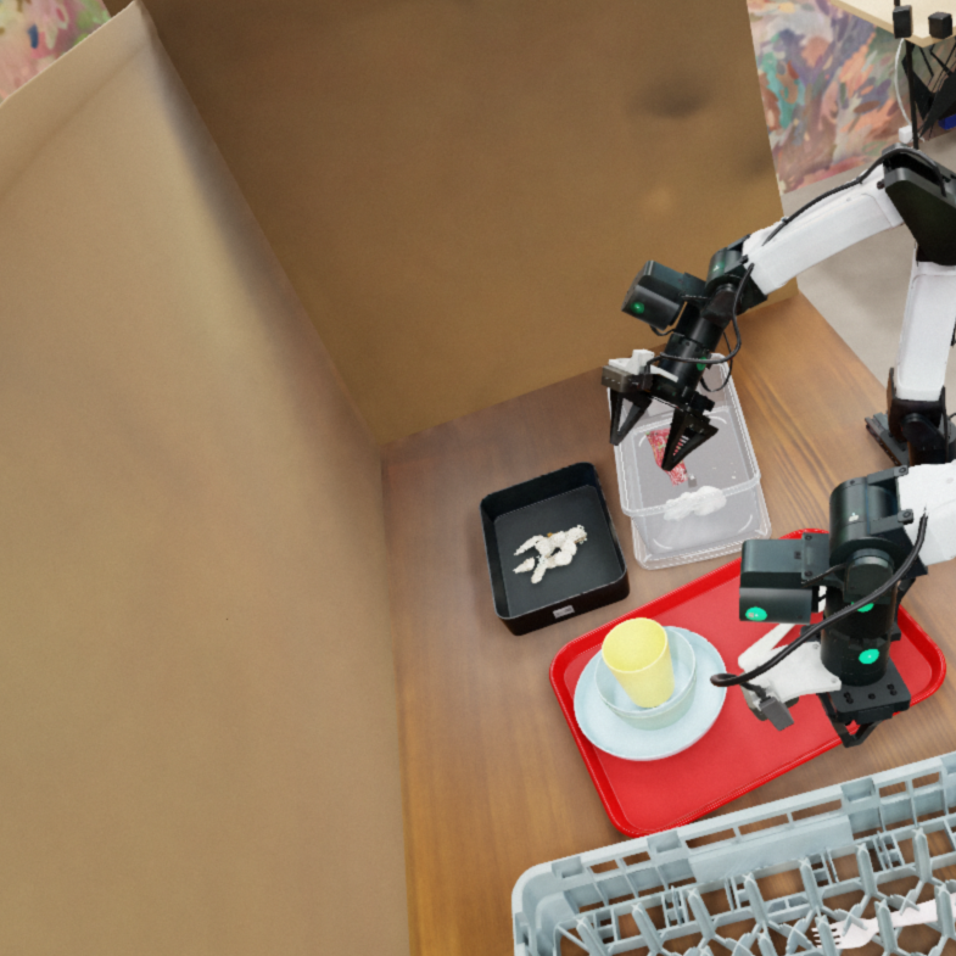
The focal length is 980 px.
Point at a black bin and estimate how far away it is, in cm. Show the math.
Pixel: (501, 516)
Opposite edges: (488, 569), (614, 527)
Size in pixels = √((614 − 488)² + (569 − 527)²) = 133 px
Actual size ≈ 18.9 cm
Depth = focal length × actual size ÷ size in pixels = 980 × 18.9 ÷ 133 = 139.3 cm
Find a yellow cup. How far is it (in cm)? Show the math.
Pixel: (638, 648)
Opposite edges: (630, 620), (645, 707)
Size in pixels = √((645 − 630)² + (707 − 620)²) = 88 px
Actual size ≈ 10.1 cm
Depth = focal length × actual size ÷ size in pixels = 980 × 10.1 ÷ 88 = 112.5 cm
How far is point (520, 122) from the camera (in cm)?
147.0
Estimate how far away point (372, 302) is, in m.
1.58
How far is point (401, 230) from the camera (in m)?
1.53
